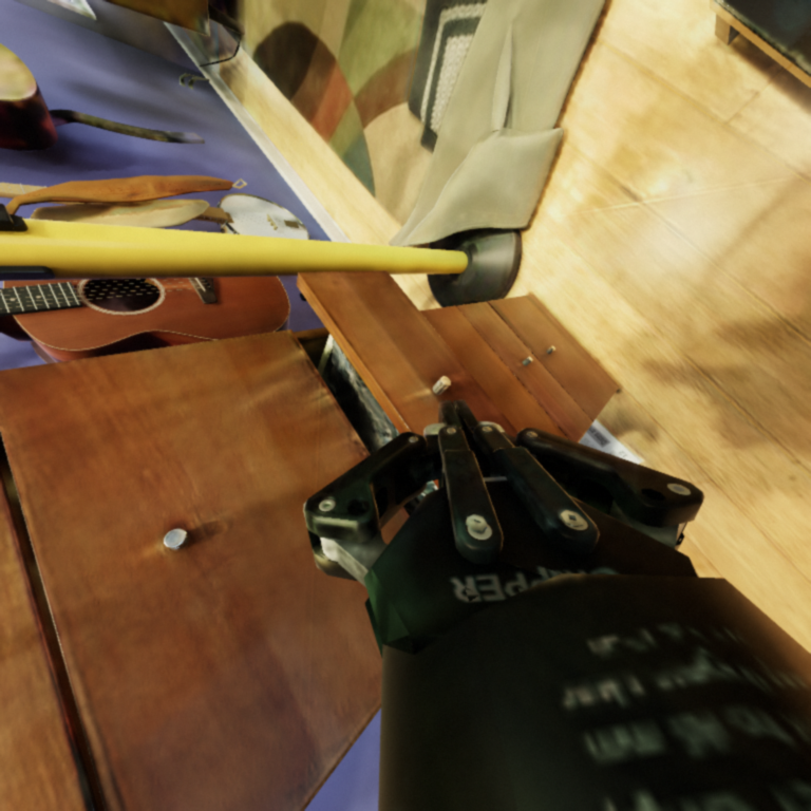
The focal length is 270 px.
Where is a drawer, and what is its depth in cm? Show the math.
Position in the image: (566, 370)
Opposite edges: (511, 297), (606, 404)
Size in pixels = sqrt((606 - 511)**2 + (404 - 297)**2) = 143 px
Real size ~ 34.7 cm
Depth = focal length * real size / size in pixels = 270 * 34.7 / 143 = 65.5 cm
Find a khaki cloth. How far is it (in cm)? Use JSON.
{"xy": [482, 113], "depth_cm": 70.4}
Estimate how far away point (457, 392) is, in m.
0.285
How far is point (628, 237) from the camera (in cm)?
62.5
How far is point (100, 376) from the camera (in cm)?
22.3
